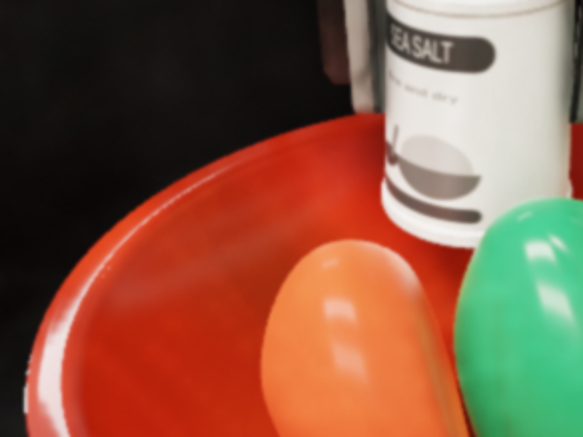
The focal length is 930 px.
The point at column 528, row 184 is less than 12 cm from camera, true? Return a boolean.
False

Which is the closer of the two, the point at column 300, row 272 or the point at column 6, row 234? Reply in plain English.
Of the point at column 300, row 272 and the point at column 6, row 234, the lower depth value goes to the point at column 300, row 272.

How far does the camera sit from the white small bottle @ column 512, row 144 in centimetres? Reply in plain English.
The distance from the camera to the white small bottle @ column 512, row 144 is 18.4 cm.

